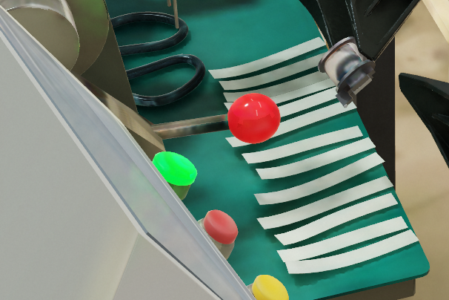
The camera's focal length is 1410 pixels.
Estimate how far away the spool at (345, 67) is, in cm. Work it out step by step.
Real span ≈ 3.6 cm
Opposite edges: (329, 49), (362, 88)
Span in pixels = √((362 − 329)² + (88 − 49)²) = 51 px
Depth = focal length × real span ÷ span in pixels = 1410 × 3.6 ÷ 51 = 99.5 cm
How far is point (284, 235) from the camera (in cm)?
99.6
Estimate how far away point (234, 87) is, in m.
1.12
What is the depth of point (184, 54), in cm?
115.4
